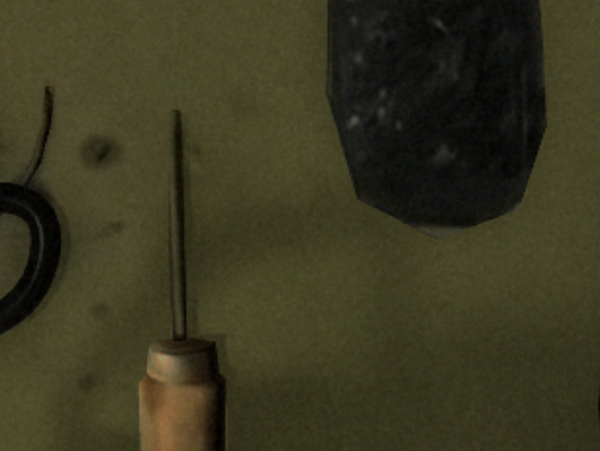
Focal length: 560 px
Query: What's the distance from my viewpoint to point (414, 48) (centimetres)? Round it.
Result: 15
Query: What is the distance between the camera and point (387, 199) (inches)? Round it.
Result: 6
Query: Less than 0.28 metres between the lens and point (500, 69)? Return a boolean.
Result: true
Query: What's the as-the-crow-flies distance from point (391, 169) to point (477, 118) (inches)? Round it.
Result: 1
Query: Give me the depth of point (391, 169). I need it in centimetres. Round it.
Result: 15
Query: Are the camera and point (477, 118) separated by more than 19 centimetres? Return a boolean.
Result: false
